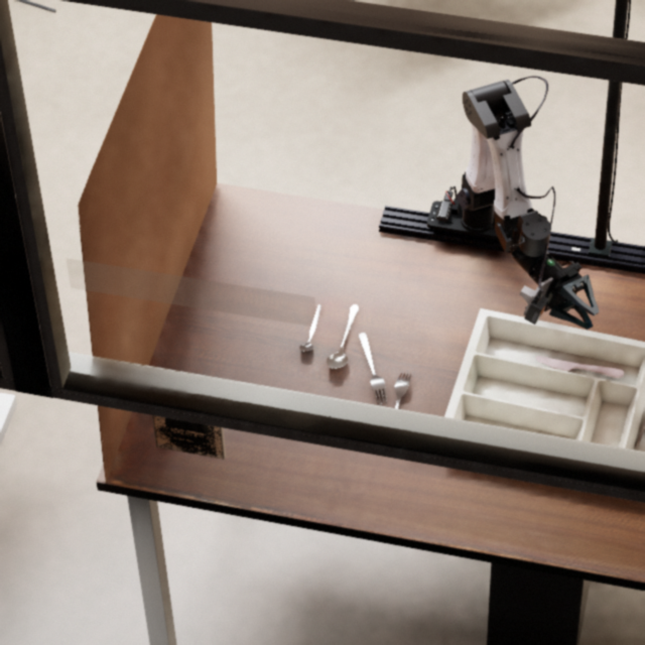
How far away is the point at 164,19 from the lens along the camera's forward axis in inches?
158.68

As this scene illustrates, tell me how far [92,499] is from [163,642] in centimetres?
56.3

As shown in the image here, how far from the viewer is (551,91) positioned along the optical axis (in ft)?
19.643

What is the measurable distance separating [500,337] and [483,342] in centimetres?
5.0

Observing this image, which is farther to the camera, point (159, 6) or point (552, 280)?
point (552, 280)

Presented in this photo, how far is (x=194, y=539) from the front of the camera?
5.070 m

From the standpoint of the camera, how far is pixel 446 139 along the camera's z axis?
587.9 cm

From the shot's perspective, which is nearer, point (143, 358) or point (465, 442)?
point (465, 442)

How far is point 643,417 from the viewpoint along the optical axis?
4323 millimetres

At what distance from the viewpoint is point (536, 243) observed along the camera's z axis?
4.254 meters

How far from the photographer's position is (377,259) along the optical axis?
4610 mm

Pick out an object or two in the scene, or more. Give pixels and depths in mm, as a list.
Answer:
- pale pink plastic knife (550, 362): 4413 mm
- large silver spoon (334, 362): 4427 mm
- silver fork (380, 382): 4377 mm

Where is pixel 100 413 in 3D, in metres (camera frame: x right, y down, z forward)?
(-0.403, 0.166, 4.101)

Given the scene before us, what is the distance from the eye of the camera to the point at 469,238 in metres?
4.615

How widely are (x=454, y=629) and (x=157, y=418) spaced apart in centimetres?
112.9

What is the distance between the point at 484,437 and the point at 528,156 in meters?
2.127

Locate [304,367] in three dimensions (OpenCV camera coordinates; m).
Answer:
(-0.035, 0.088, 4.429)

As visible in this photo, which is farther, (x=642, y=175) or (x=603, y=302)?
(x=642, y=175)
